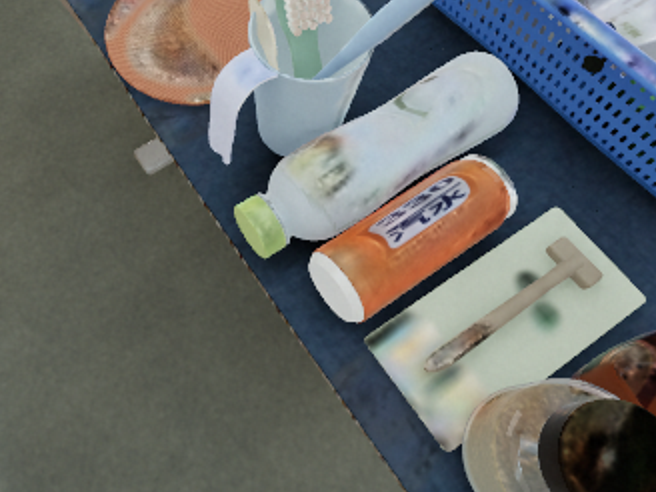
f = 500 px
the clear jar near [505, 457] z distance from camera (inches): 11.1
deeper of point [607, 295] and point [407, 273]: point [607, 295]
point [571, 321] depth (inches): 15.1
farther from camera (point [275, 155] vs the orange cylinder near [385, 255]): point [275, 155]
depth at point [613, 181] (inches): 17.2
